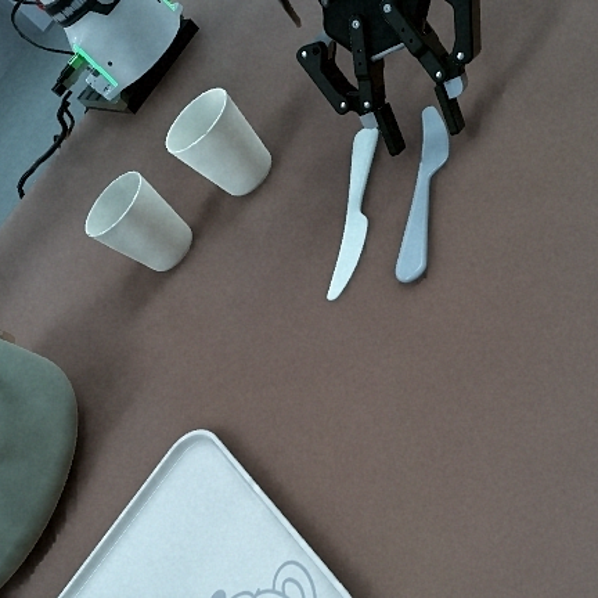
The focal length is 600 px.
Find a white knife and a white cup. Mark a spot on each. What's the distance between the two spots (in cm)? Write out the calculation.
White knife: at (357, 224), depth ≈ 47.5 cm
White cup: at (209, 139), depth ≈ 54.0 cm
Difference in the image plane ≈ 15.3 cm
Depth difference = 54.0 − 47.5 = 6.5 cm
Straight-line distance = √(difference in the image plane² + depth difference²) = √(15.3² + 6.5²) = 16.6 cm
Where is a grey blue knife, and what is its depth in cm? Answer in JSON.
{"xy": [431, 154], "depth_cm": 46.6}
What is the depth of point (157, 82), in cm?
92.8
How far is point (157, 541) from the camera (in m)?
0.429
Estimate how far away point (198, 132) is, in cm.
60.6
